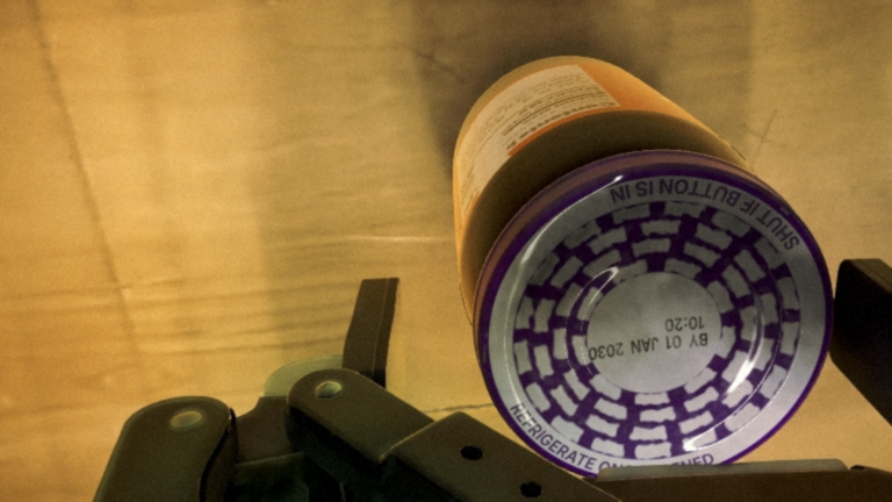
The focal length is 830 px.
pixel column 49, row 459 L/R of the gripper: Left
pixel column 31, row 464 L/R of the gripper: Left
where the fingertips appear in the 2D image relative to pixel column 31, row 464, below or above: Above
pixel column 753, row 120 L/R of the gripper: Right
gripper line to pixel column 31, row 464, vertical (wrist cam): Down by 4.7 in
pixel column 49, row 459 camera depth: 12.4 in
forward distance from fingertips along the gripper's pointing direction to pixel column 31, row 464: 4.3 in
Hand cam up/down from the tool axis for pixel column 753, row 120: Up
